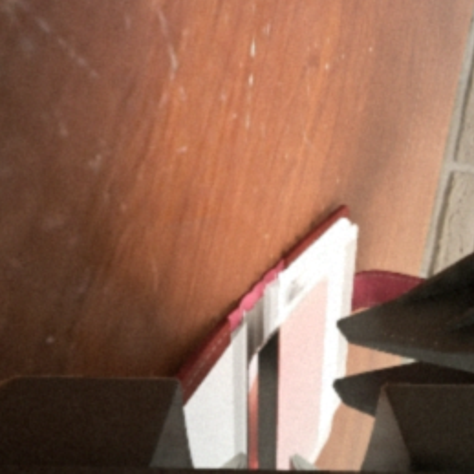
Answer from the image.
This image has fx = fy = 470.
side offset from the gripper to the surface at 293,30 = 7 mm to the right
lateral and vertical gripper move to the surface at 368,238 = 59 mm to the right, then 4 mm up
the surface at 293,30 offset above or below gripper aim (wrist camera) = 126 mm up
